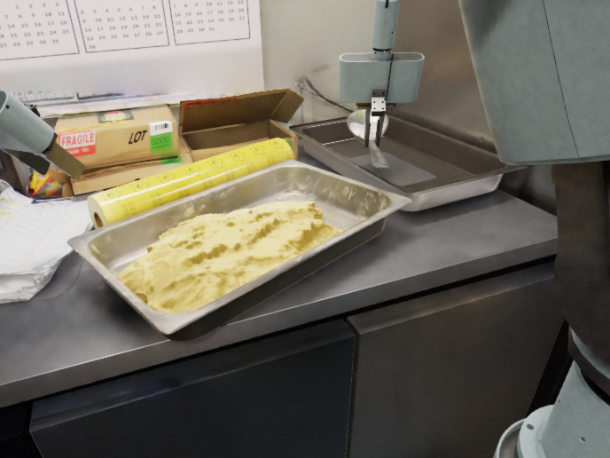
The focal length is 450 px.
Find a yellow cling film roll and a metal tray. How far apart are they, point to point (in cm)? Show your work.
Yellow cling film roll: pixel (222, 172), depth: about 94.6 cm
Metal tray: pixel (340, 193), depth: about 94.3 cm
Difference across the image: about 25.3 cm
Depth difference = 94.6 - 94.3 = 0.3 cm
Distance = sqrt(difference across the image^2 + depth difference^2) = sqrt(25.3^2 + 0.3^2) = 25.3 cm
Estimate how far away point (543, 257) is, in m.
0.867
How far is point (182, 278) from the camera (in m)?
0.678
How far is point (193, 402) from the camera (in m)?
0.673
